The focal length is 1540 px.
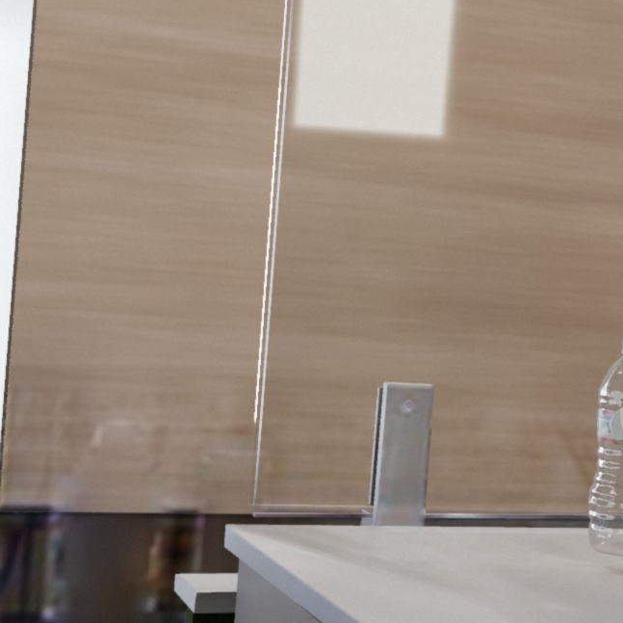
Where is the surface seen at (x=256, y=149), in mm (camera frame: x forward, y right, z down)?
(1854, -66, -195)

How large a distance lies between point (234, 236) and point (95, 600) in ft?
1.497

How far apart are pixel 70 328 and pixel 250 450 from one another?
0.867 feet

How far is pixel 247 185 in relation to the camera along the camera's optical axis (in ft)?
6.079

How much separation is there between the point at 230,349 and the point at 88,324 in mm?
174

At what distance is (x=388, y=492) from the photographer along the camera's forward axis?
4.878 ft

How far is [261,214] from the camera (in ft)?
6.103

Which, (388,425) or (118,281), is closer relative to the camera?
(388,425)

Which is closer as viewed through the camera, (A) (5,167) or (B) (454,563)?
(B) (454,563)

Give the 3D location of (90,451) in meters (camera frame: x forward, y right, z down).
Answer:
(1.810, -0.257, 0.162)

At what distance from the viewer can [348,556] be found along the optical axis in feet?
4.268

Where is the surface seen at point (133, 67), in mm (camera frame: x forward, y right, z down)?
(1800, -208, -285)

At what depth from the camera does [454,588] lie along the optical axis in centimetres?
119.7

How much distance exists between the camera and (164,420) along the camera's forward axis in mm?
1836

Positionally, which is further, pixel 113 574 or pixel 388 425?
pixel 113 574

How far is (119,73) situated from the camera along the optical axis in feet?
5.891

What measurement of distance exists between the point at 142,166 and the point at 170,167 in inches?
1.32

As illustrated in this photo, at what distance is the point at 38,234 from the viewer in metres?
1.777

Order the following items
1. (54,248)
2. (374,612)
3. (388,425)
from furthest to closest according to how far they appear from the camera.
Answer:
(54,248) > (388,425) > (374,612)

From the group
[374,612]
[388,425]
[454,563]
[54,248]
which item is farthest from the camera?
[54,248]

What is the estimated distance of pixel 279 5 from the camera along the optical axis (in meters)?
1.853

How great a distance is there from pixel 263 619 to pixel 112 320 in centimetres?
60.3

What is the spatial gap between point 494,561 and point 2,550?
694 millimetres
